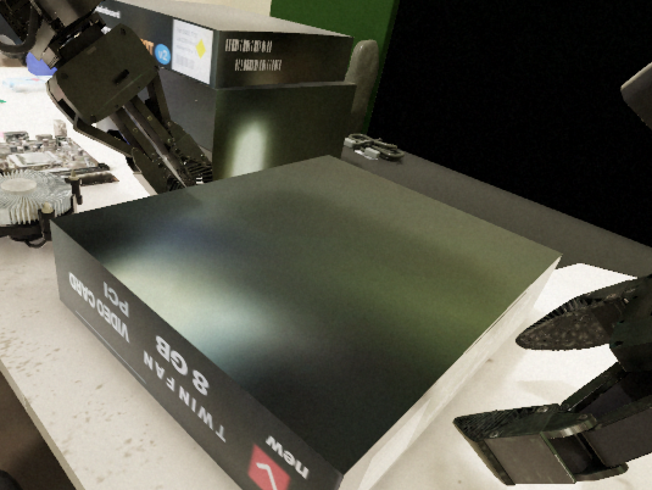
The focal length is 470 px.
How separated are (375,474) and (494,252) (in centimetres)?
22.9

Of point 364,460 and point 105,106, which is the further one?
point 105,106

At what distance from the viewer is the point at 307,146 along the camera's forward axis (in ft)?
2.112

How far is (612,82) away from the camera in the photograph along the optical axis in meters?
0.686

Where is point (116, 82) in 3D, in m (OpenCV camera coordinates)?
(-0.173, -0.133, 0.378)

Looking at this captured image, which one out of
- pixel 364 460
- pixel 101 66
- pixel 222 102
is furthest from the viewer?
pixel 222 102

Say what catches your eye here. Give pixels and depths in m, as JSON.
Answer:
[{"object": "silver finned heatsink", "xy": [7, 190], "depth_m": 0.388}, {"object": "black box", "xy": [280, 315], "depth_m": 0.277}, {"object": "round finned cpu cooler", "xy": [28, 235], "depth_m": 0.397}]

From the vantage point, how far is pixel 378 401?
23.2 centimetres

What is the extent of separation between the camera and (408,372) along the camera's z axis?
25.6 centimetres

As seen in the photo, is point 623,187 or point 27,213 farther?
point 623,187

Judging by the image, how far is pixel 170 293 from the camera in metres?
0.273

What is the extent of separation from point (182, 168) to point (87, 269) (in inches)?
6.52

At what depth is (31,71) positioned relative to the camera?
3.005ft

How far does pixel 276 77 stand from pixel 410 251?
0.986 ft

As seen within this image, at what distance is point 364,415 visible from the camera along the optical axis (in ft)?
0.730

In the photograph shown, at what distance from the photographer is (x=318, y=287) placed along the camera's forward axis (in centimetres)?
31.2

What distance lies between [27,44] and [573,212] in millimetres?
728

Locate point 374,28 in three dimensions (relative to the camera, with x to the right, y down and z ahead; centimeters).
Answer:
(8.1, -38.3, 88.3)
